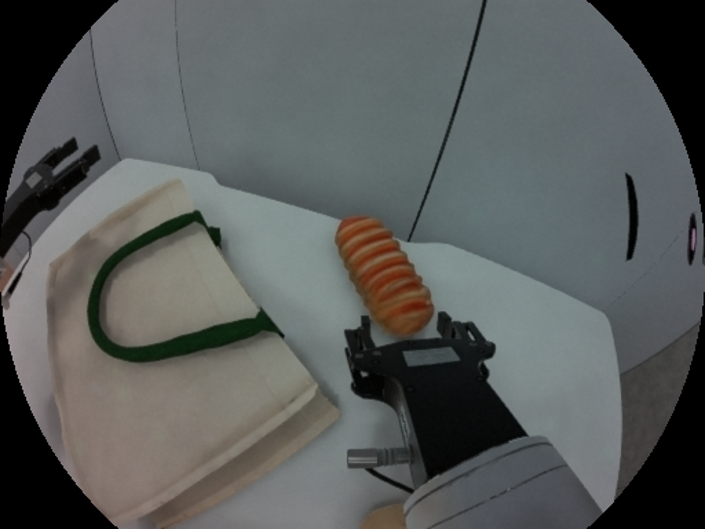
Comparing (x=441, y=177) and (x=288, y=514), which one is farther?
(x=441, y=177)

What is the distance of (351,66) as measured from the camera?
193 mm

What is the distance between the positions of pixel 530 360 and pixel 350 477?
0.23 m

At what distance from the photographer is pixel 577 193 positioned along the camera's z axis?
7.43 inches

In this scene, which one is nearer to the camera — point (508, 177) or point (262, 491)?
point (262, 491)

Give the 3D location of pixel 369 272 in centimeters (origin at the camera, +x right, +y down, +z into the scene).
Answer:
(1.6, 0.7, 23.3)

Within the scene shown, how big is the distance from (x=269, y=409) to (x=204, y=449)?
0.05 meters

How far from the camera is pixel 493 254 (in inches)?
11.89

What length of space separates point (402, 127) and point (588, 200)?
243 millimetres

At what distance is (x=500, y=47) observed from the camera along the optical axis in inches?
5.03

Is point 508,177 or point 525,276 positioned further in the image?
point 525,276

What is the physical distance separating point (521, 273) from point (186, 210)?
45.1 cm

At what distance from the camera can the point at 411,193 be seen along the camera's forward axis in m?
0.29

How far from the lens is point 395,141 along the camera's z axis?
24.4cm

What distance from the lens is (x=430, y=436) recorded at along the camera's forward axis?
0.227ft

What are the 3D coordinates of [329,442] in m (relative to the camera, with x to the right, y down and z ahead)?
(-0.018, 0.142, 0.158)

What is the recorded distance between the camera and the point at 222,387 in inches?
4.98
